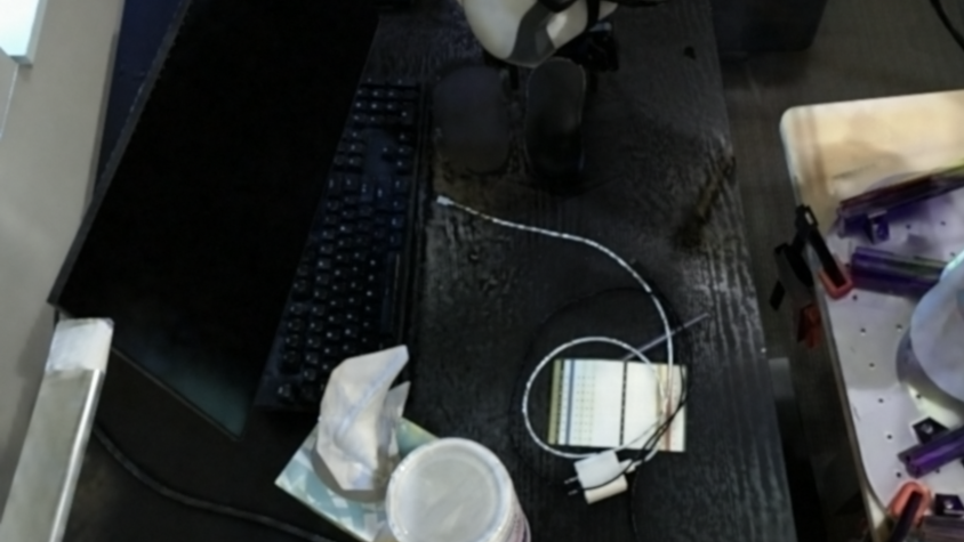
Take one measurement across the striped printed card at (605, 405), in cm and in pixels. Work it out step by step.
Physical size ≈ 9.6 cm
Edges: (603, 445), (608, 359)
Size in pixels = √((608 - 603)² + (445 - 359)²) = 86 px
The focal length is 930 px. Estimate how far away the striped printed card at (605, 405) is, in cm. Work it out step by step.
Depth = focal length · physical size / size in pixels = 930 · 9.6 / 86 = 103.8 cm
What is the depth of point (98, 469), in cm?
100.3
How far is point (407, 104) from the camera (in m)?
1.151
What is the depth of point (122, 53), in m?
1.230
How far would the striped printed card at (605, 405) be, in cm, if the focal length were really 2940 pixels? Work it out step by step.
Depth = focal length · physical size / size in pixels = 2940 · 9.6 / 86 = 328.2 cm
